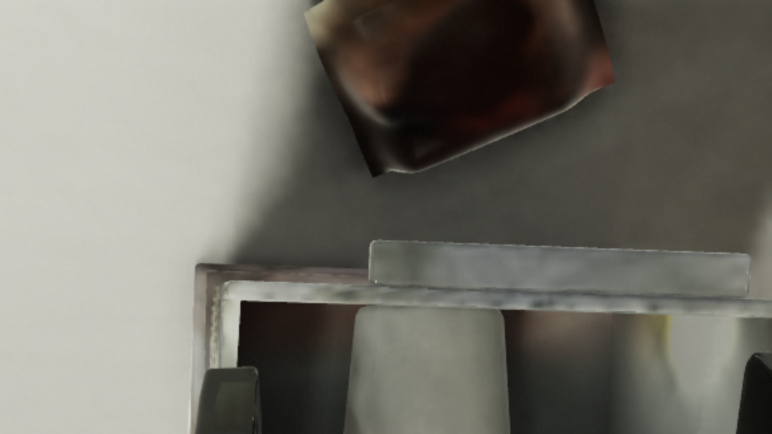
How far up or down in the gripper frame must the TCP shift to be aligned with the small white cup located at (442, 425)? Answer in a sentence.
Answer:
The small white cup located at (442, 425) is 4.3 centimetres down.
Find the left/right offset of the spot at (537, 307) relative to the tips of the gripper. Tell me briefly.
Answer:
Approximately 1.0 centimetres right.
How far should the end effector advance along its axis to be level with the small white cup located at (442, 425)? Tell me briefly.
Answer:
Looks like 8.6 centimetres.
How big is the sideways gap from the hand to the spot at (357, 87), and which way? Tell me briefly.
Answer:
Estimate: 1.4 centimetres left.
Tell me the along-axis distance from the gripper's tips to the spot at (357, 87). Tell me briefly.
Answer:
Approximately 9.6 centimetres.
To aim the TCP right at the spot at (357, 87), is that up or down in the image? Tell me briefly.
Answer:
Direction: up.
